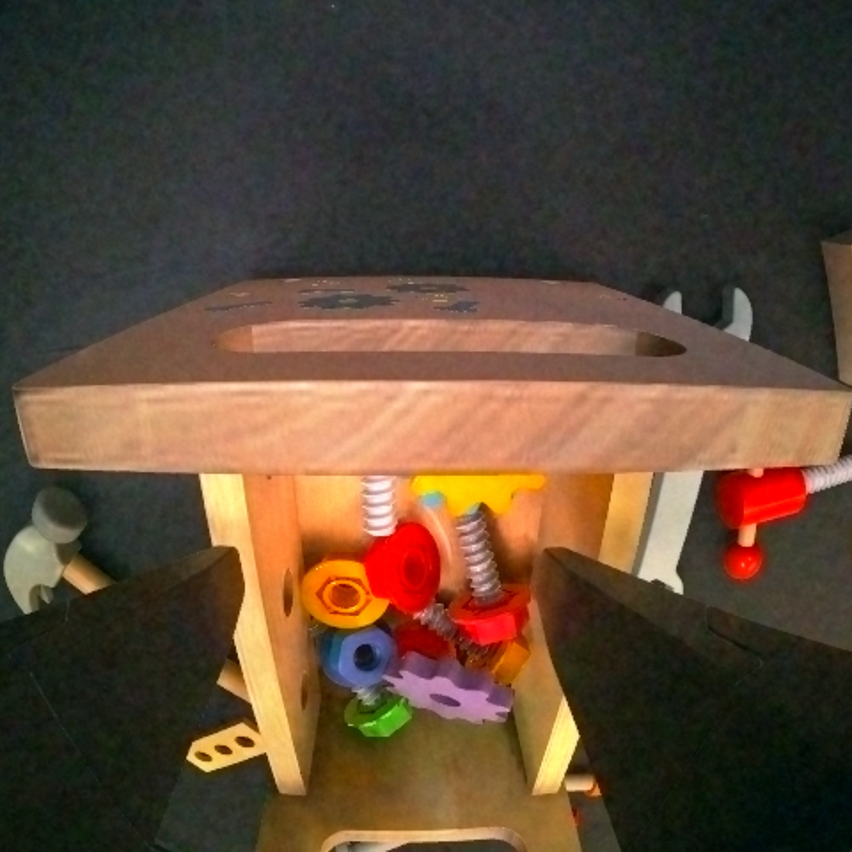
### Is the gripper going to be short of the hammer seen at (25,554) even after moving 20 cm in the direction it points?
nope

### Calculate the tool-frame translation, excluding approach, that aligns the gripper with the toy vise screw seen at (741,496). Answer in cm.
Aligning the claw with the toy vise screw seen at (741,496) in the end effector's frame takes 14.3 cm to the right and 3.9 cm down.

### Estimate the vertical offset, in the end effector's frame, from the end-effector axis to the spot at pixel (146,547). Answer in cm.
The up/down move of the end effector in its own frame that lines it up with the spot at pixel (146,547) is 7.5 cm down.

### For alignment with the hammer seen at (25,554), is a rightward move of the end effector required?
nope

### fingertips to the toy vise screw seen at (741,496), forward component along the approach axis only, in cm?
Along the gripper's pointing direction, the toy vise screw seen at (741,496) lies ahead of the fingertips by 8.8 cm.

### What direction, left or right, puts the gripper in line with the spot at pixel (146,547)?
The lateral correction needed for the spot at pixel (146,547) is to the left.

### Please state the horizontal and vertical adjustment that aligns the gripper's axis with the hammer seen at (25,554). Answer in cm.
Aligning the claw with the hammer seen at (25,554) in gripper coordinates takes 16.8 cm to the left and 6.8 cm down.

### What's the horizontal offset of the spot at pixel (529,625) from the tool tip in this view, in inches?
The arm's lateral step to align the jaws with the spot at pixel (529,625) is 2.2 in to the right.

